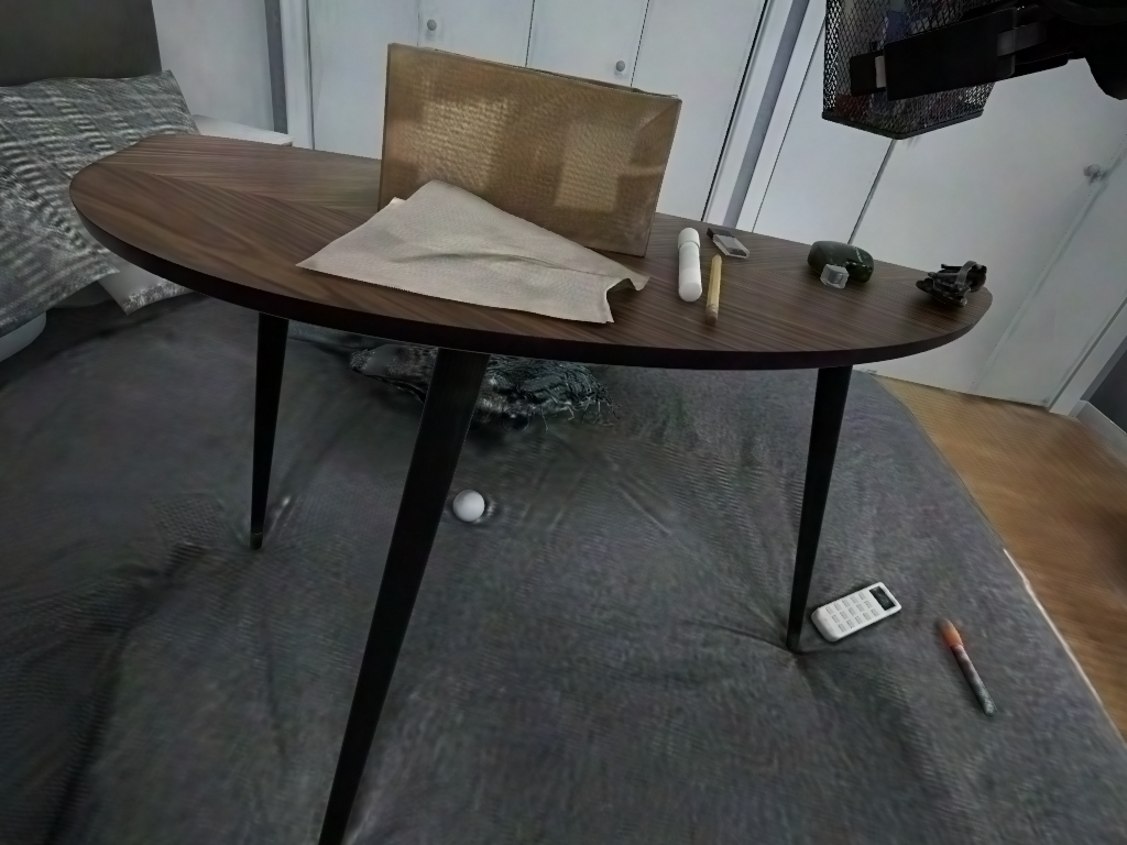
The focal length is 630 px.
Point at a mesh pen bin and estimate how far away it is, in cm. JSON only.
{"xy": [977, 110], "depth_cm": 37.8}
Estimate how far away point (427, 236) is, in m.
0.380
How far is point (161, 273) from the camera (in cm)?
32.0
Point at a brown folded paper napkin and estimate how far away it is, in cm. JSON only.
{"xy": [516, 254], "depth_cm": 38.0}
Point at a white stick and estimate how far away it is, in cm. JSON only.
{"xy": [691, 244], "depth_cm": 46.6}
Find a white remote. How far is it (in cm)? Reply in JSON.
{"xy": [848, 610], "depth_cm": 85.0}
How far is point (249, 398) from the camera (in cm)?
99.3
